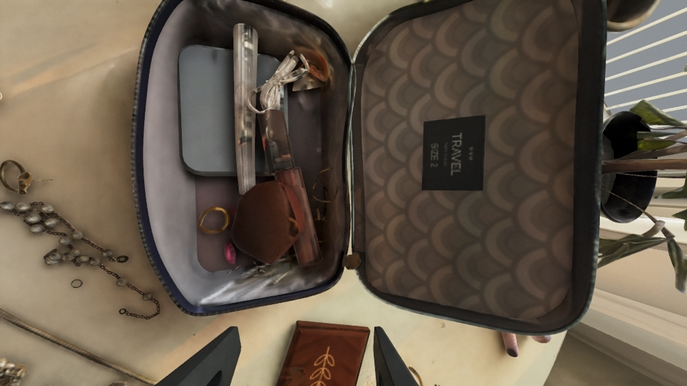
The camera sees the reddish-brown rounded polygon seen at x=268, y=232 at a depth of 6in.
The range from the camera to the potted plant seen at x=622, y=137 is 9in.
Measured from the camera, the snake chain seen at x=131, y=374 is 6in away.
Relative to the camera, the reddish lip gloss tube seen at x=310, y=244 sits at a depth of 7in.
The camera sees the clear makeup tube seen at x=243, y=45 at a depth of 6in.
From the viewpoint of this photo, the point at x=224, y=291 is 6in away.
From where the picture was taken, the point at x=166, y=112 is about 5in away.
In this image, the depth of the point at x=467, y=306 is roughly 5in.
